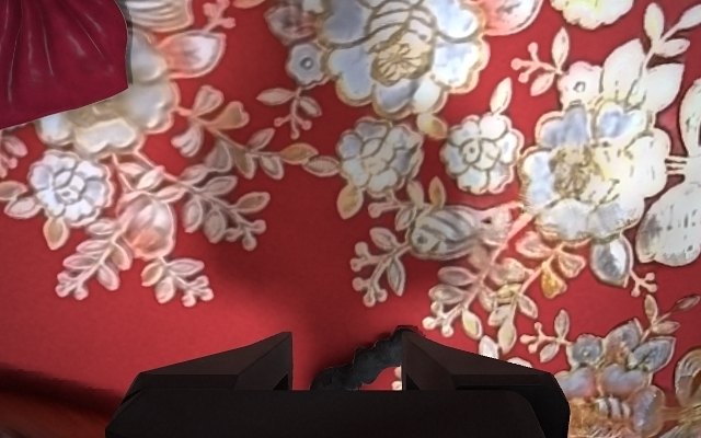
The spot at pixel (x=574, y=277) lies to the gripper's right.
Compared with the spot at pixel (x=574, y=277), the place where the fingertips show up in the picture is lower.
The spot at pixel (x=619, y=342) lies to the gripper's right.
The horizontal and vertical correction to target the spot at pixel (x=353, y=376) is 0.1 inches right and 1.8 inches down.
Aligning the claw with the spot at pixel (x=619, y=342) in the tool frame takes 4.3 inches right and 1.3 inches down.
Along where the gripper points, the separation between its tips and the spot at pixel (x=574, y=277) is 2.7 inches.
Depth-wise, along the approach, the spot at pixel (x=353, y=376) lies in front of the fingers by 2.4 inches.
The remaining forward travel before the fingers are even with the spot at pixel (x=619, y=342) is 2.7 inches.
